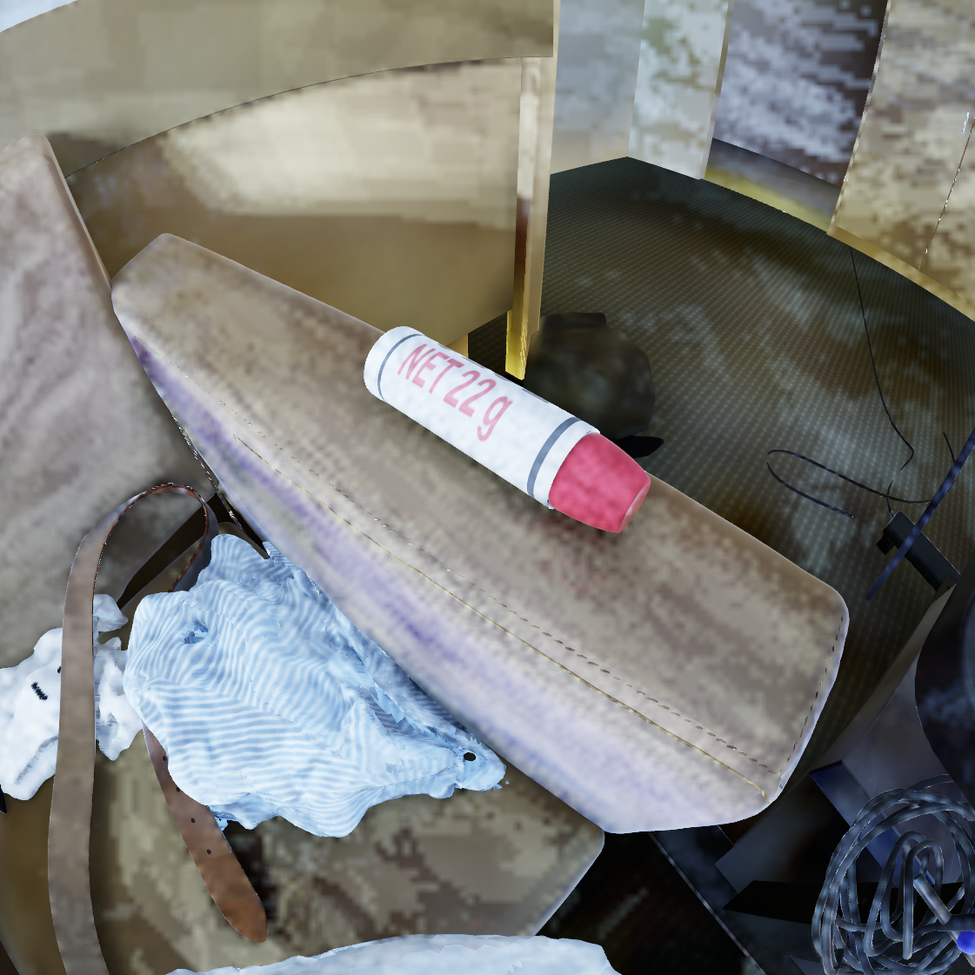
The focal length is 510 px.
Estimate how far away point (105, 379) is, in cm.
35.7
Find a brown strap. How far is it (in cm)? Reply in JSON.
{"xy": [82, 718], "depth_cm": 29.1}
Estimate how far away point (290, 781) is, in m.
0.27
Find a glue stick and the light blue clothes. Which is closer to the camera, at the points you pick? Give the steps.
Glue stick: at (435, 382), depth ≈ 19.9 cm
Light blue clothes: at (286, 690), depth ≈ 30.3 cm
Depths: 19.9 < 30.3
Answer: glue stick
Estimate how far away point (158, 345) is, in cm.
29.0
